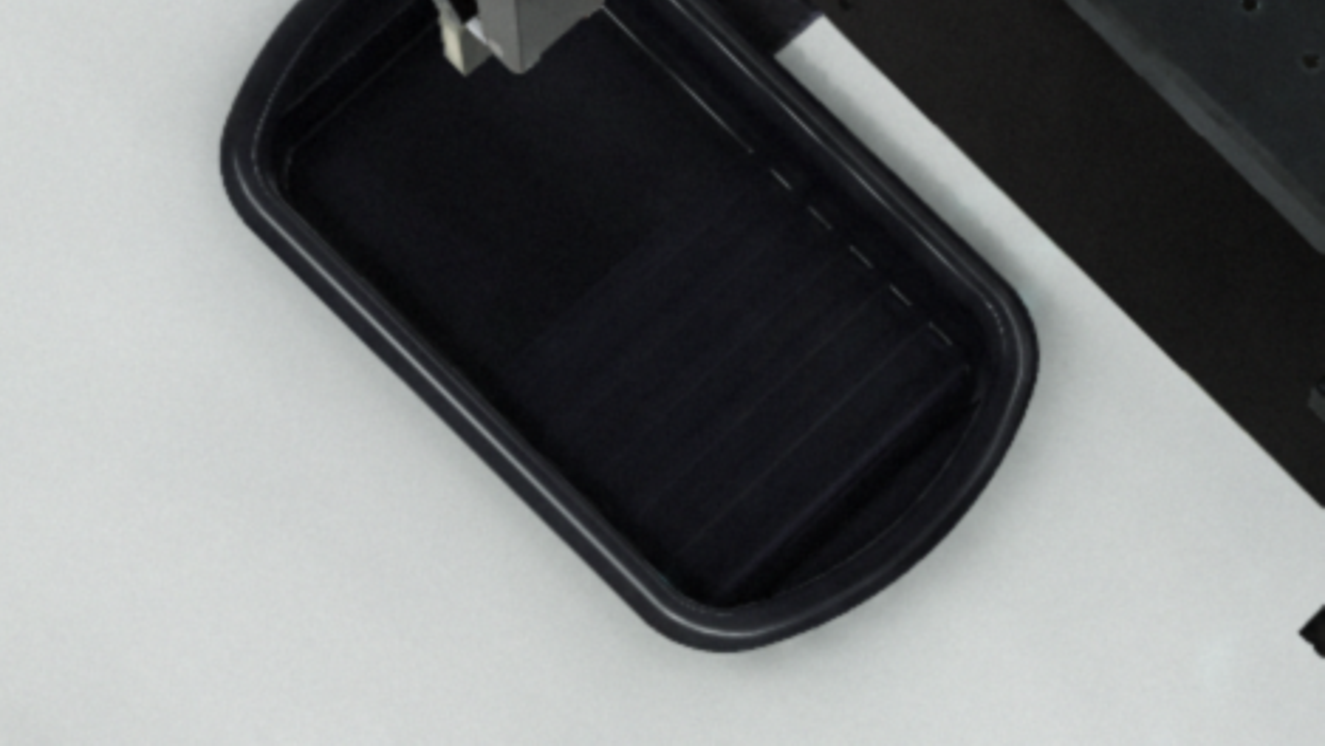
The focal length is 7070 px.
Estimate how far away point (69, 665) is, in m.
2.123
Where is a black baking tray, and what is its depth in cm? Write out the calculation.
Position in the image: (673, 199)
Endpoints: (455, 434), (804, 85)
Span in the image = sqrt((804 - 455)^2 + (434 - 85)^2) = 494 px
Physical span ≈ 15.4 cm
Depth = focal length * physical span / span in the image = 7070 * 15.4 / 494 = 220.4 cm
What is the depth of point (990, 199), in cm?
217.5
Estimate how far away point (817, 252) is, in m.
2.165
